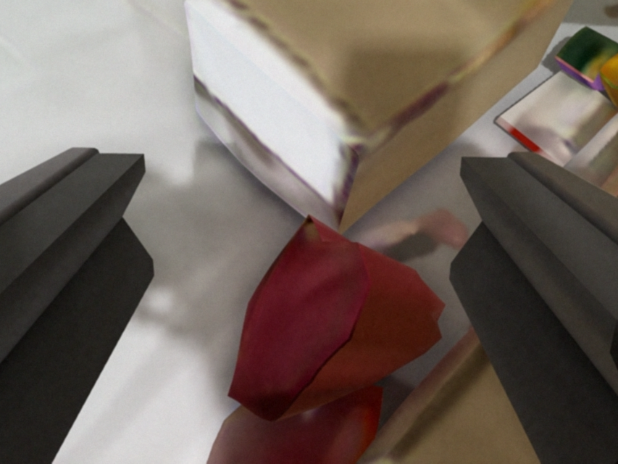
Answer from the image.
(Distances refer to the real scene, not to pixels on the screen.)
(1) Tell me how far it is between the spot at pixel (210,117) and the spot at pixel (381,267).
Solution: 6.6 centimetres
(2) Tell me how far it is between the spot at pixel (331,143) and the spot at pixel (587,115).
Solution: 9.9 centimetres
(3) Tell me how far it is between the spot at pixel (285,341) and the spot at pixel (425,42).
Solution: 7.4 centimetres
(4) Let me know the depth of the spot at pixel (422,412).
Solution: 12.3 centimetres
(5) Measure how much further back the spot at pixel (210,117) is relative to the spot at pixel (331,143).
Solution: 3.2 centimetres
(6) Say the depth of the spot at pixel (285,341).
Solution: 12.1 centimetres
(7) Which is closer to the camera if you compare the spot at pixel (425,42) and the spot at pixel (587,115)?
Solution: The spot at pixel (425,42)
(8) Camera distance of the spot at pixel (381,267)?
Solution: 12.9 centimetres
